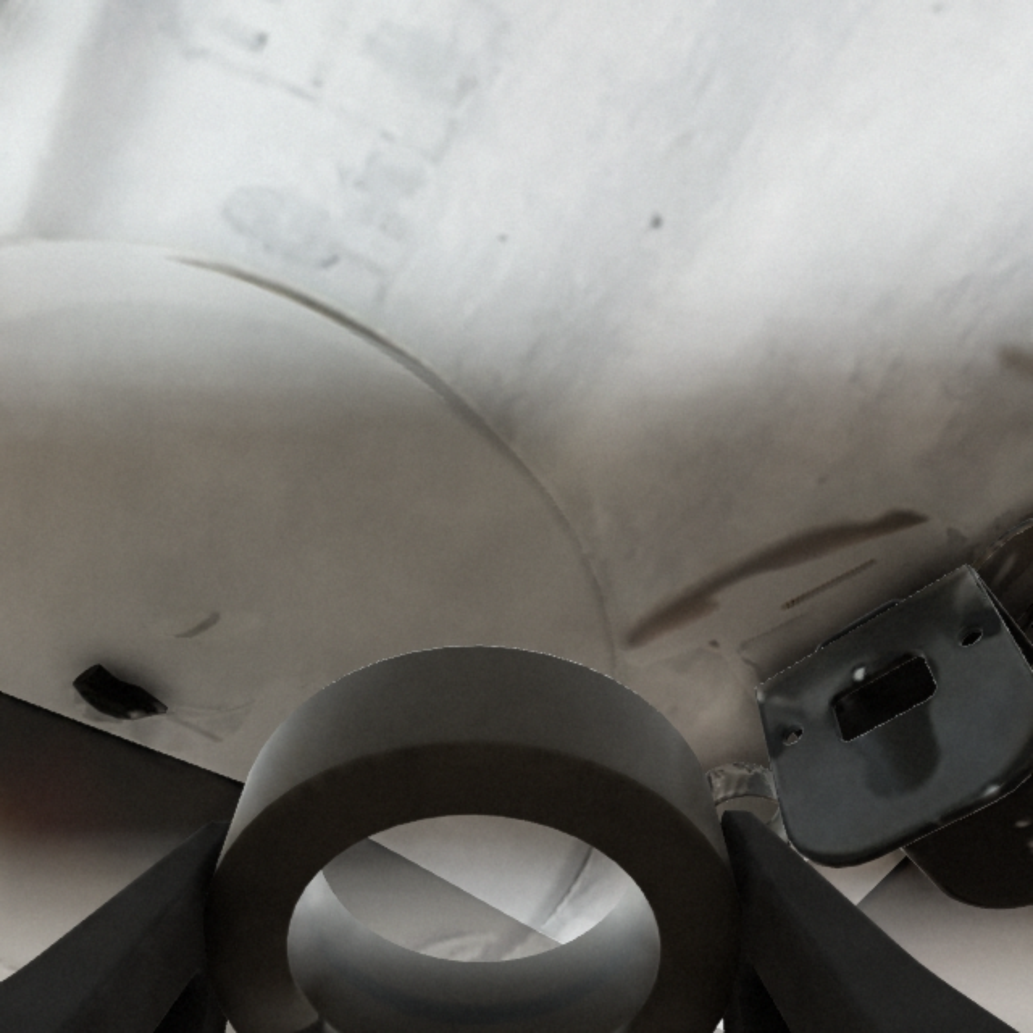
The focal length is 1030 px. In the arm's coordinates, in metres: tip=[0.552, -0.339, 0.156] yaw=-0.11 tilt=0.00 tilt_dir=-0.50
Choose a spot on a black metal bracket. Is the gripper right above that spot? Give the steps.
Black metal bracket: at (957, 767)
Where the gripper would land: (494, 555)
Error right in the picture ≈ 0.065 m
Error up in the picture ≈ -0.008 m
Picture right, in the arm's axes = (cos(yaw), sin(yaw)) = (cos(-0.11), sin(-0.11)) = (0.994, -0.110)
Picture up, in the arm's axes = (-sin(yaw), cos(yaw)) = (0.110, 0.994)
Move = error right * picture right + error up * picture up = 0.065 * (0.994, -0.110) + (-0.008) * (0.110, 0.994) = (0.064, -0.015) m
Goal = tip + move = (0.552, -0.339) + (0.064, -0.015) = (0.616, -0.354) m
Length of the move = sqrt(0.064^2 + (-0.015)^2) = 0.066 m
Lined up (within 0.02 m)? 0.066 >= 0.02, so no
